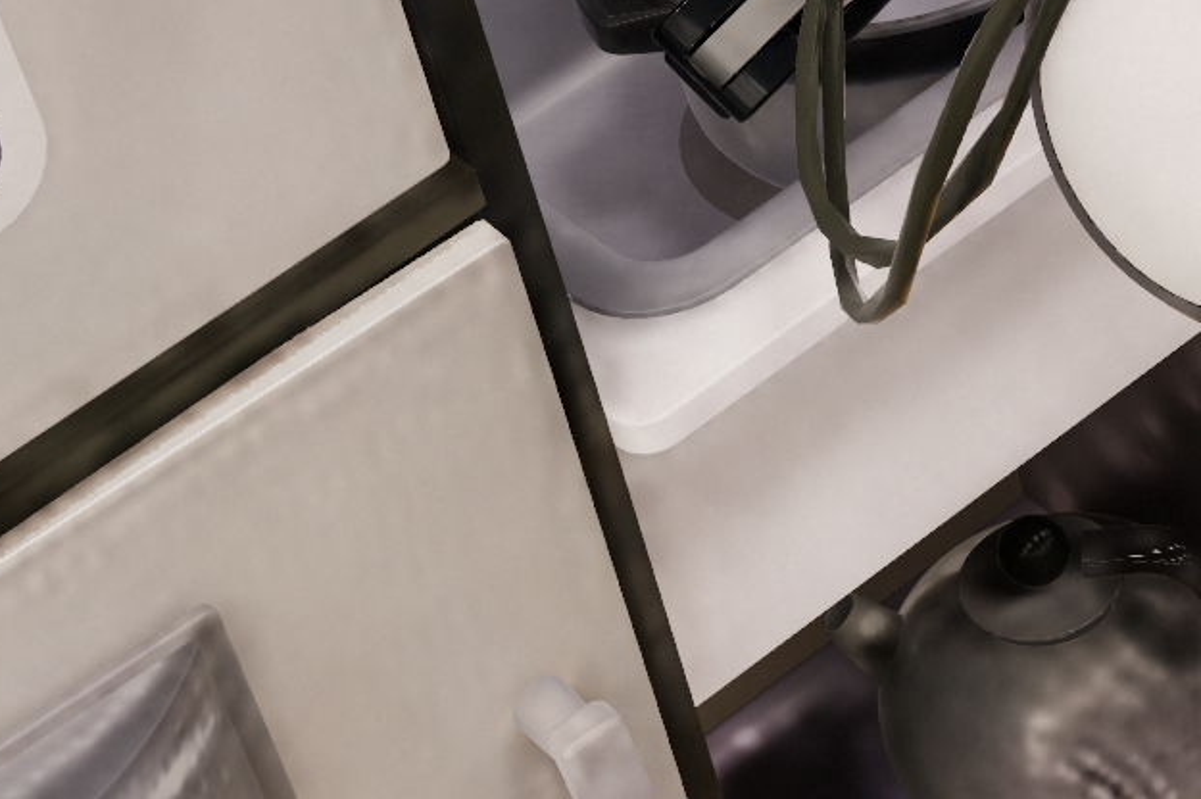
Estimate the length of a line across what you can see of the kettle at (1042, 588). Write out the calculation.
Real size: about 3.9 cm
Edge pixels: (1010, 522), (1066, 635)
Size in pixels = sqrt((1066 - 1010)^2 + (635 - 522)^2) = 126 px
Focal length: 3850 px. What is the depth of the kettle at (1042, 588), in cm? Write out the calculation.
Depth = focal length * real size / size in pixels = 3850 * 3.9 / 126 = 119.2 cm
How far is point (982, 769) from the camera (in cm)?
119.6
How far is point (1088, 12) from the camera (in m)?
0.599
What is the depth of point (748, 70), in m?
0.801
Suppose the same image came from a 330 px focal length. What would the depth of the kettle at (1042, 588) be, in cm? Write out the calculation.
Depth = focal length * real size / size in pixels = 330 * 3.9 / 126 = 10.2 cm
